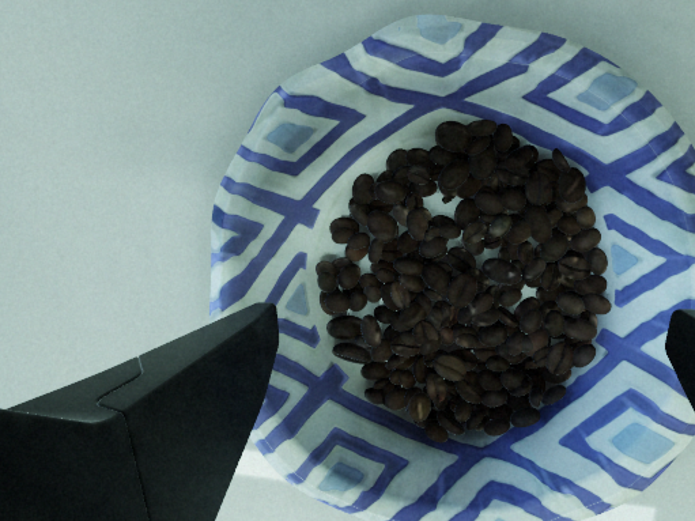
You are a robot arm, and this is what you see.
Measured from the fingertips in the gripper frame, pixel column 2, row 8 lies 0.156 meters to the left, 0.073 meters up and 0.089 meters forward.
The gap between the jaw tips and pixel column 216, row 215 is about 0.079 meters.
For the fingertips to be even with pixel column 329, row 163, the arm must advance 0.060 meters.
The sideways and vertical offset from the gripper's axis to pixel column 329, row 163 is 0.040 meters to the left and 0.025 meters up.
